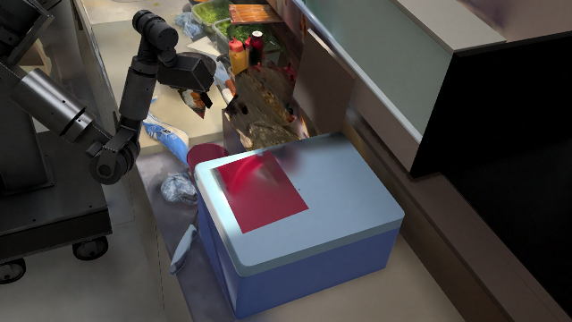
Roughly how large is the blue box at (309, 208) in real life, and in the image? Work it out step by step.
Actual span ≈ 46.0 cm
Edge pixels: (205, 246), (382, 183)
Span in pixels = √((382 - 205)² + (246 - 183)²) = 188 px
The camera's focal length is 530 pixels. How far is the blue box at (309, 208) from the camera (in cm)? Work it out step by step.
Distance from the camera = focal length · actual span / span in pixels = 530 · 46.0 / 188 = 129.7 cm
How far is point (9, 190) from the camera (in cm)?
204.2
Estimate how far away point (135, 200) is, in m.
2.12
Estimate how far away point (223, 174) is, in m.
1.28
